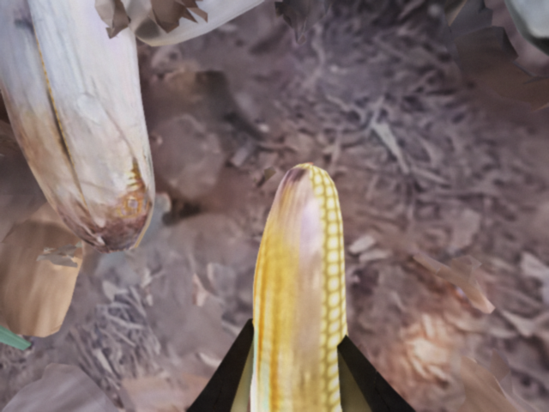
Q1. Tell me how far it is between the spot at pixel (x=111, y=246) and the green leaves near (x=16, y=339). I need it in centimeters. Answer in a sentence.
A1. The direct distance between the spot at pixel (x=111, y=246) and the green leaves near (x=16, y=339) works out to 15.6 centimeters.

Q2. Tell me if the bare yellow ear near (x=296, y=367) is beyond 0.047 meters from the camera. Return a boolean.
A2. true

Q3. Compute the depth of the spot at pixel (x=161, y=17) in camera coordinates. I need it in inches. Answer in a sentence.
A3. The spot at pixel (x=161, y=17) lies at roughly 4.8 inches from the camera.

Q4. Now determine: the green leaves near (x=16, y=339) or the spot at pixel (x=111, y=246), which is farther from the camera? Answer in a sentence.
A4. For the green leaves near (x=16, y=339) versus the spot at pixel (x=111, y=246), the deeper object is the green leaves near (x=16, y=339).

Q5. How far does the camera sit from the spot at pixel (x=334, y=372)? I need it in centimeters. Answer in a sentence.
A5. The distance between the lens and the spot at pixel (x=334, y=372) is 9.6 centimeters.

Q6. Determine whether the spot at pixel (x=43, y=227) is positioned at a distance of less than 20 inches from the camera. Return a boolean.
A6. true

